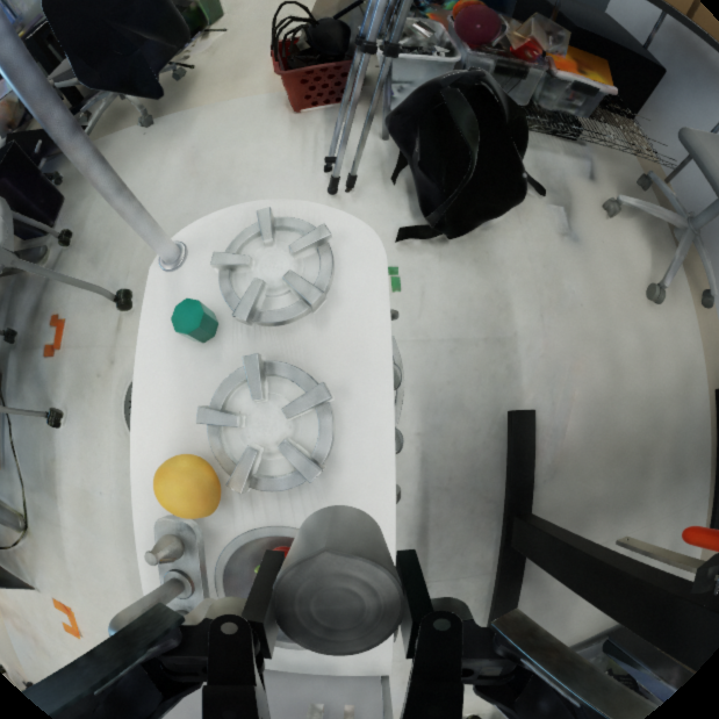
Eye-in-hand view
the yellow round toy located at 181,489 approach depth from fingertips:
140 millimetres
offset from gripper axis to the toy tap knob located at 163,548:
left by 176 millimetres; down by 120 millimetres
claw tip to the grey burner grate located at 280,423 distance:
216 millimetres
Camera frame vertical offset sign from the gripper's centerline for the green octagonal block:
up
forward TCP travel left to the green octagonal block:
204 millimetres
